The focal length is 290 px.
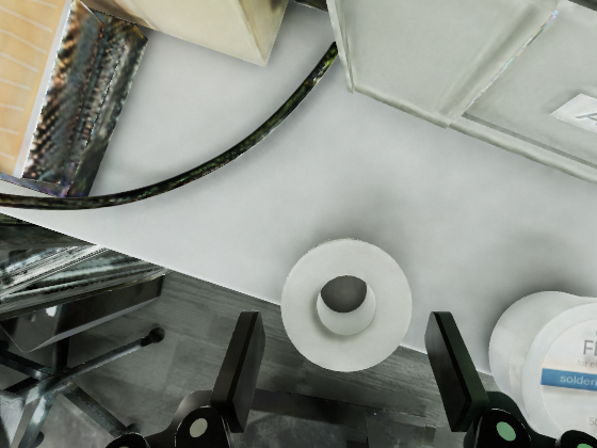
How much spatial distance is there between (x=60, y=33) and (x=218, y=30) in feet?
0.200

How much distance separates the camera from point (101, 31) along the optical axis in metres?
0.147

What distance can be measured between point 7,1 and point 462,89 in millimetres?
180

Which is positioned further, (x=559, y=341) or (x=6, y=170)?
(x=6, y=170)

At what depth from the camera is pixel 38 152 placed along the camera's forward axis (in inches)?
5.35

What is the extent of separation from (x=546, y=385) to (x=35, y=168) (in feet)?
0.740

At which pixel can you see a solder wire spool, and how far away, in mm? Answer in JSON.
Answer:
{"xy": [321, 328], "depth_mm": 113}

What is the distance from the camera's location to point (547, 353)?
0.103 meters

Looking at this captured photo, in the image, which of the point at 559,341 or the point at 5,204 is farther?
the point at 5,204

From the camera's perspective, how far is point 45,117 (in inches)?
5.30

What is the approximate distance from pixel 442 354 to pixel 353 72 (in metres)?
0.106

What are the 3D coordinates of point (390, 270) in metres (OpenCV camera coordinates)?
(0.038, 0.018, 0.110)

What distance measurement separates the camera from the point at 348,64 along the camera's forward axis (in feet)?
0.311

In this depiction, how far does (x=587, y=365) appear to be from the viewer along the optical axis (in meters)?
0.101

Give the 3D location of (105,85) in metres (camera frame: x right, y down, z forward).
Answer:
(-0.086, -0.064, 0.148)

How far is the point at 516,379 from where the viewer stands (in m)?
0.108

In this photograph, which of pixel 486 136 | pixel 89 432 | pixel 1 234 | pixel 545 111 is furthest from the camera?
pixel 89 432

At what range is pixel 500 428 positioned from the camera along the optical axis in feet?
0.242
